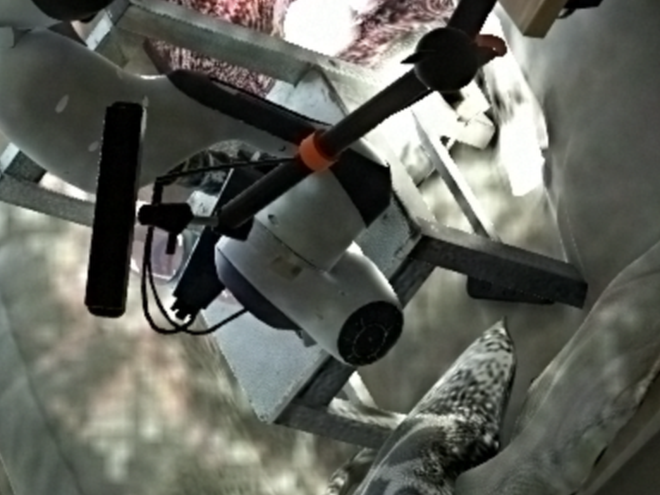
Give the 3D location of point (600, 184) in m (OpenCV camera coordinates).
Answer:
(0.269, -0.062, 4.206)

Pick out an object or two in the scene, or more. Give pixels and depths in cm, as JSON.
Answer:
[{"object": "grey cloth", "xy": [653, 303], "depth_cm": 401.5}]

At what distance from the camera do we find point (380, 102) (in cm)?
332.3

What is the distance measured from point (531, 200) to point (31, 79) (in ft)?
2.967

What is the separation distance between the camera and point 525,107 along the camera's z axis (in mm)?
4313

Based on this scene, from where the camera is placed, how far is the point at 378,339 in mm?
3827

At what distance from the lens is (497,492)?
3.994 m

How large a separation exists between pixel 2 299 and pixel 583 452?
826mm

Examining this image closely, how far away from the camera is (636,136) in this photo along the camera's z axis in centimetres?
417.6

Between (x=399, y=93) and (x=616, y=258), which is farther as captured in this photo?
(x=616, y=258)

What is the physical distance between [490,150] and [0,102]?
0.945 meters

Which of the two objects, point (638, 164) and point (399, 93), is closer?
point (399, 93)

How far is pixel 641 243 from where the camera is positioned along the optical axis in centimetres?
415.9

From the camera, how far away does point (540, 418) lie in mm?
4022

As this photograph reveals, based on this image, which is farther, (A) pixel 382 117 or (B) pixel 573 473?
(B) pixel 573 473

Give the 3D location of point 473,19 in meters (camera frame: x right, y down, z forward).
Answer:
(0.112, -0.177, 3.292)

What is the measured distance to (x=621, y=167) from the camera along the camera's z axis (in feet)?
13.737

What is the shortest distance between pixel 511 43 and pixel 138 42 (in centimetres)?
41.7
